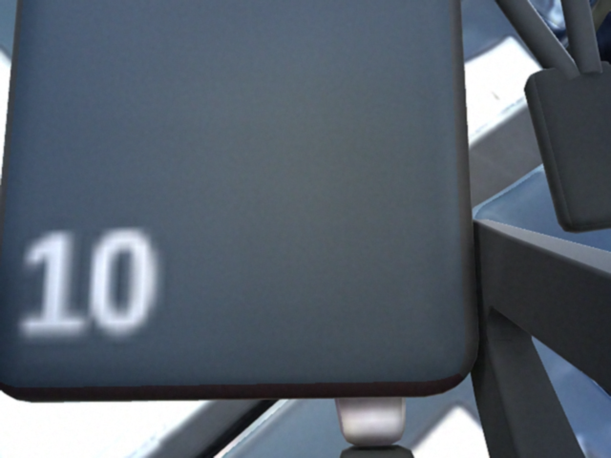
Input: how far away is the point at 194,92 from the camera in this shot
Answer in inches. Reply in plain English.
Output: The camera is 3.3 inches from the point at 194,92.
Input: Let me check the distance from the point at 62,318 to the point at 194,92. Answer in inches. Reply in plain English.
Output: It comes to 1.4 inches.
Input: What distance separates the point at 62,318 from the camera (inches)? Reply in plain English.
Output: About 3.2 inches from the camera.
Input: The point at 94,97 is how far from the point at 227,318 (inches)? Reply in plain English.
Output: I'd say 1.5 inches.
